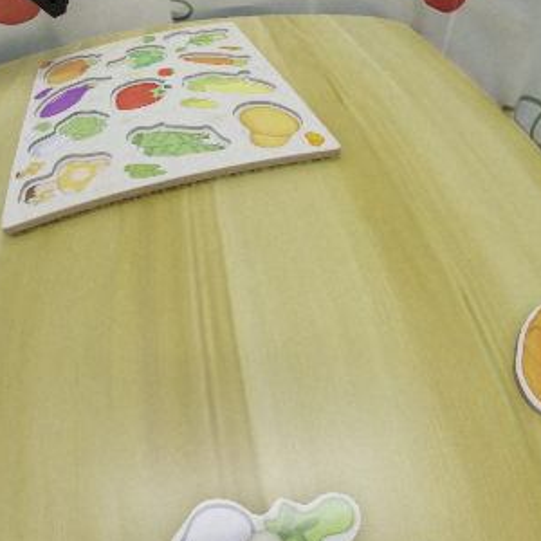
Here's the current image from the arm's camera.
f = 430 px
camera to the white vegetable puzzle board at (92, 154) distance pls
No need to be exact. 28 centimeters
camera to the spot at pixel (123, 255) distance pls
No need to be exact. 23 centimeters
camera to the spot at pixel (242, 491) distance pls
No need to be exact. 15 centimeters
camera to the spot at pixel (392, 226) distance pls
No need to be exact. 24 centimeters
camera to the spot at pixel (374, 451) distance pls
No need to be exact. 16 centimeters
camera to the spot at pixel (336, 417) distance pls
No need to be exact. 17 centimeters
